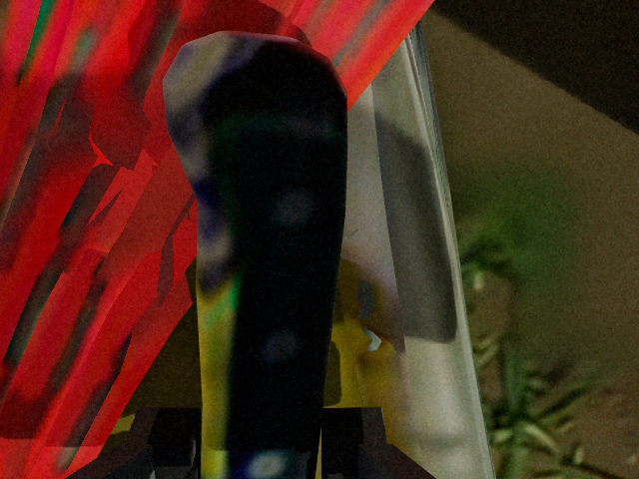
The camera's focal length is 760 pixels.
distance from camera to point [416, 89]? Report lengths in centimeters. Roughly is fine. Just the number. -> 18
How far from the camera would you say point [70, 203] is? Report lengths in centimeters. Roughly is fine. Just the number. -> 16
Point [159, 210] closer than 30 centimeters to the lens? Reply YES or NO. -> YES
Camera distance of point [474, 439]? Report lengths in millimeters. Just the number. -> 201
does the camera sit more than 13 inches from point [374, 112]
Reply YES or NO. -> NO
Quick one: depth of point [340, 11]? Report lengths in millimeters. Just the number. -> 151
